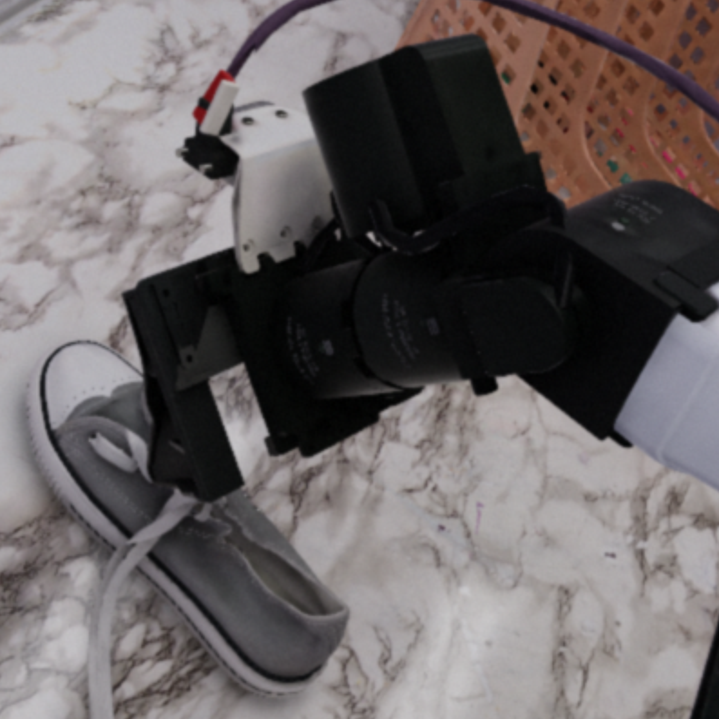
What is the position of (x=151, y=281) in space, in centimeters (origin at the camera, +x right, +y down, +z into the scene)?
(-8.8, -3.3, 45.5)

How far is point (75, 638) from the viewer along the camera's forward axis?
0.597 m

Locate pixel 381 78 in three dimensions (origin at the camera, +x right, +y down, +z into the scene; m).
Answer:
(0.008, -0.100, 0.391)

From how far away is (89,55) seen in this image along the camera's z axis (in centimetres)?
87.7

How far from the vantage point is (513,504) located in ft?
2.582

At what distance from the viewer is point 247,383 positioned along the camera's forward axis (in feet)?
2.464

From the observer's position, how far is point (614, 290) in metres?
0.335

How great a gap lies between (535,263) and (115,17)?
2.216 ft

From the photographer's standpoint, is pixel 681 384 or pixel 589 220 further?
pixel 589 220

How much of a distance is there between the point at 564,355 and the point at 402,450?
0.438m

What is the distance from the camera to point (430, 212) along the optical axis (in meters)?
0.396

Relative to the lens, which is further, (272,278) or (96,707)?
(96,707)

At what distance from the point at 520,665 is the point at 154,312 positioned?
389 mm

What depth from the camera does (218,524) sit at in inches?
23.71

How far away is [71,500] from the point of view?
24.71 inches

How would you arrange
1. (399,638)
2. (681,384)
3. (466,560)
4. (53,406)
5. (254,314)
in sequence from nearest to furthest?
1. (681,384)
2. (254,314)
3. (53,406)
4. (399,638)
5. (466,560)

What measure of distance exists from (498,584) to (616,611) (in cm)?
9.3
